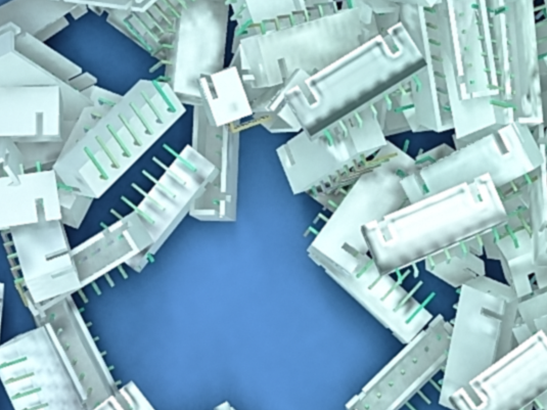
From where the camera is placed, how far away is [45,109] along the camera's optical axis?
538 millimetres

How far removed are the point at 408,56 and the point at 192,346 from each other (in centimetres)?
6.3

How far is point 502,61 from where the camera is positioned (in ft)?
1.729

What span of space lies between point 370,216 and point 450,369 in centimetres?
2.6

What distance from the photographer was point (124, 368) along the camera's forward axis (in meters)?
0.552

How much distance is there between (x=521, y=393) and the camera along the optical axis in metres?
0.511

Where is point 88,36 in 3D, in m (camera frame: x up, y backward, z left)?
(0.026, -0.558, 0.029)

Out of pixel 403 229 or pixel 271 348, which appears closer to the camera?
pixel 403 229

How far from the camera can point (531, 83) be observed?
1.736ft

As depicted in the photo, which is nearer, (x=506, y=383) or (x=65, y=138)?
(x=506, y=383)

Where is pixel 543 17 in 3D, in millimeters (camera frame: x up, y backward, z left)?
(29, -558, -42)

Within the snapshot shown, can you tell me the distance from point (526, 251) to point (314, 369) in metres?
0.042

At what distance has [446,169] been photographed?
52.9cm

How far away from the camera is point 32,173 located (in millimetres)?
537

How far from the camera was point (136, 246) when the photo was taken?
21.09 inches

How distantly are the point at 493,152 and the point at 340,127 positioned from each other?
2.3 centimetres
